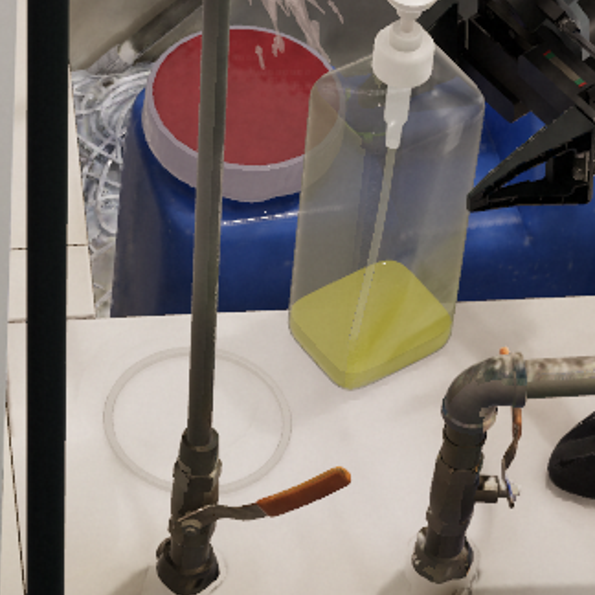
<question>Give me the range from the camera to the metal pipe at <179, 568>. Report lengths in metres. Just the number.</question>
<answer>2.10</answer>
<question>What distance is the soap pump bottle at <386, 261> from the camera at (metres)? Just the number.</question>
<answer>2.13</answer>
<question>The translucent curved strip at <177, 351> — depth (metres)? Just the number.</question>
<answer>2.21</answer>
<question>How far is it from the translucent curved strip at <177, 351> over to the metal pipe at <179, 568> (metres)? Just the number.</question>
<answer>0.17</answer>
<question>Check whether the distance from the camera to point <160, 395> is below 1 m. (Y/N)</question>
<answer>N</answer>
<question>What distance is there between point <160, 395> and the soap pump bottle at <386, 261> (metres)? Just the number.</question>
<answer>0.17</answer>
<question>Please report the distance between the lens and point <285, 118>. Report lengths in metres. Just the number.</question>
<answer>2.30</answer>
